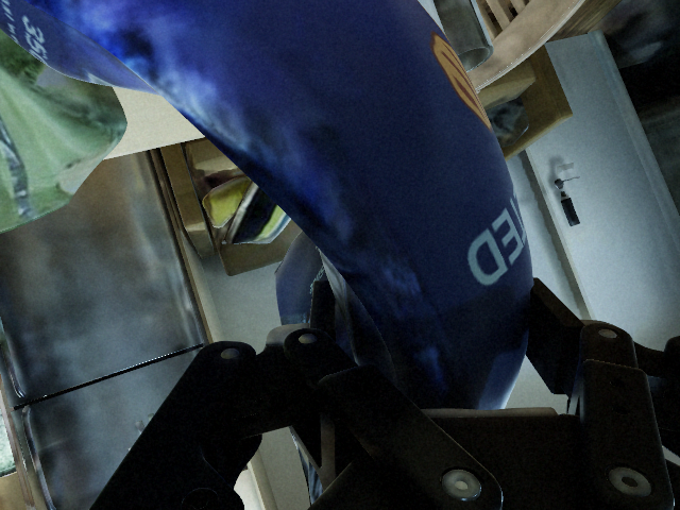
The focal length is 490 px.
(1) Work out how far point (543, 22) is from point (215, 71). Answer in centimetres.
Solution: 89.9 cm
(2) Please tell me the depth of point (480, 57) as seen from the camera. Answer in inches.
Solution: 15.4 in
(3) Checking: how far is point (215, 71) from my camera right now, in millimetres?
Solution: 92 mm
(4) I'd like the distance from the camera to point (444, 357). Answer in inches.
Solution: 4.5 in
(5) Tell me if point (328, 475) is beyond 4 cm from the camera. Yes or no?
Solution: yes
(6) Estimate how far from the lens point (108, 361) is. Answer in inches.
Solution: 74.5 in
